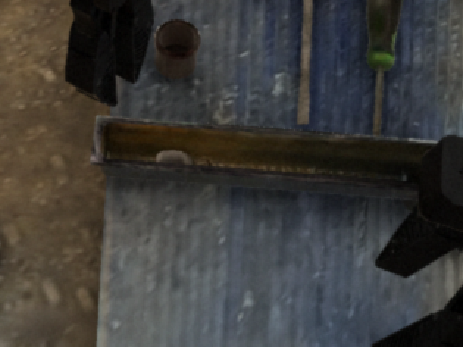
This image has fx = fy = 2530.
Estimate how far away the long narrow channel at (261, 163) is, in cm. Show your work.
Real size ≈ 4.5 cm
Endpoints: (260, 187), (265, 128)
Size in the image = √((265 − 260)² + (187 − 128)²) = 59 px
Depth = focal length × real size / size in the image = 2530 × 4.5 / 59 = 193.0 cm
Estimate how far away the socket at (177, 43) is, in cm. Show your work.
Real size ≈ 4.7 cm
Endpoints: (177, 19), (177, 79)
Size in the image = 79 − 19 = 60 px
Depth = focal length × real size / size in the image = 2530 × 4.7 / 60 = 198.2 cm
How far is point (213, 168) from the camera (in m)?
1.89
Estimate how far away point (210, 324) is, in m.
1.87
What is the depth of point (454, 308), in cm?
163.4
